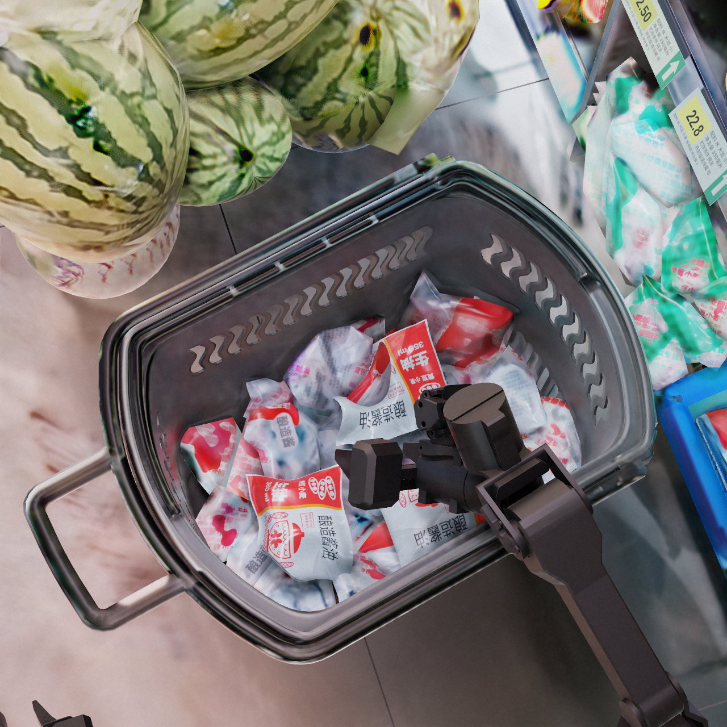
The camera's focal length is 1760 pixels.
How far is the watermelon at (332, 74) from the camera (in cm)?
195.6
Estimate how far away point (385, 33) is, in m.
1.937
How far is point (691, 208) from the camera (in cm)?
183.2
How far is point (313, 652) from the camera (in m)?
1.591
